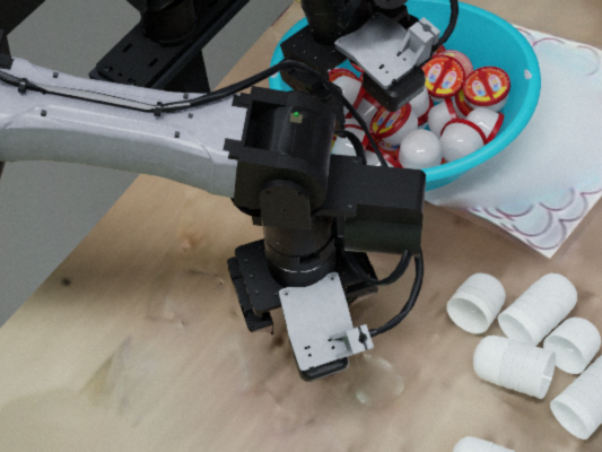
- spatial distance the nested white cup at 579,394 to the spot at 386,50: 35.8 cm
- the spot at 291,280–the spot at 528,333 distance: 29.4 cm
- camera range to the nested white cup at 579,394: 97.9 cm
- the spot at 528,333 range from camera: 105.9 cm
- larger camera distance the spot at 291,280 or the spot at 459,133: the spot at 459,133
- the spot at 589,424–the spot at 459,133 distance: 32.0 cm
